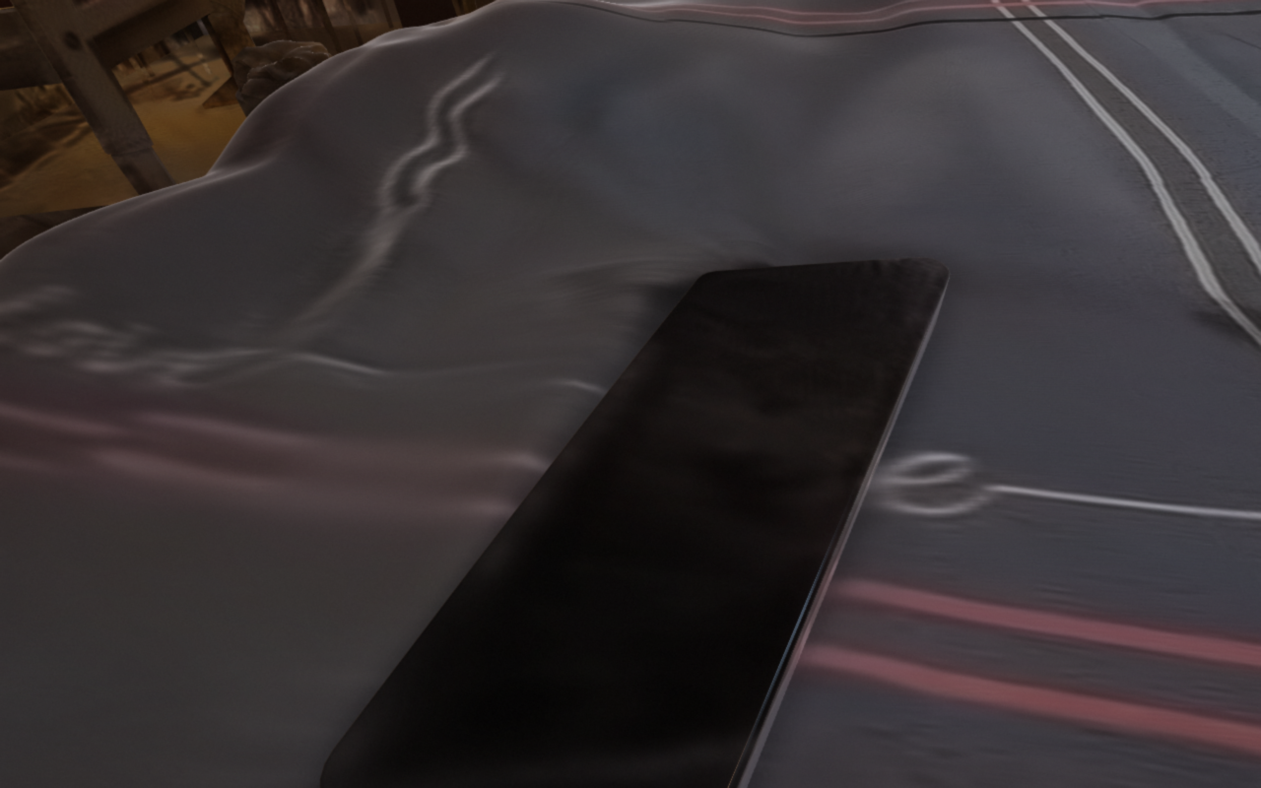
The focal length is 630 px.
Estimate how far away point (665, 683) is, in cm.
9.8
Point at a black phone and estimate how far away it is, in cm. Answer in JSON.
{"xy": [532, 676], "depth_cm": 10.1}
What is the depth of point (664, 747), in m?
0.092
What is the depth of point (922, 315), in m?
0.151
